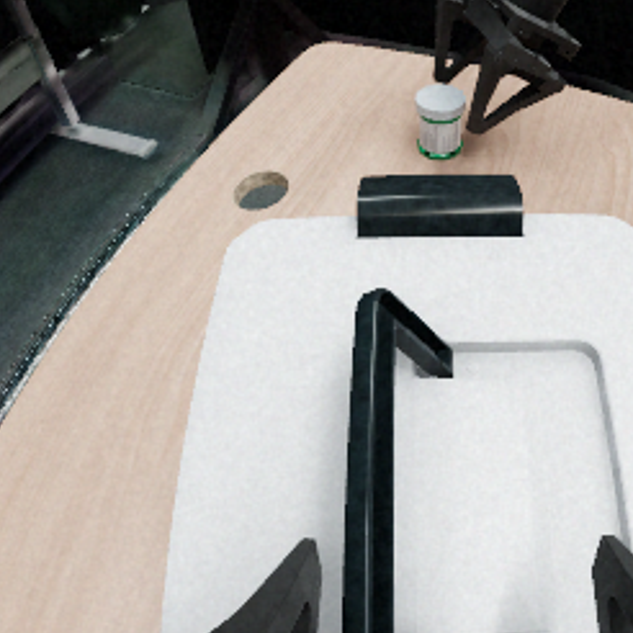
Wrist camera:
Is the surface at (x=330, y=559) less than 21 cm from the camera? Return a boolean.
True

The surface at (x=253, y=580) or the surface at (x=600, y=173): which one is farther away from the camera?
surface at (x=600, y=173)

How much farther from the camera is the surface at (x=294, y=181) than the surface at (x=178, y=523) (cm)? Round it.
29

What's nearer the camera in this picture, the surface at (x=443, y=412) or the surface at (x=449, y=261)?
surface at (x=443, y=412)

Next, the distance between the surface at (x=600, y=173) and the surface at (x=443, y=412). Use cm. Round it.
35

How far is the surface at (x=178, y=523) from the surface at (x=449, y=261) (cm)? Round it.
13

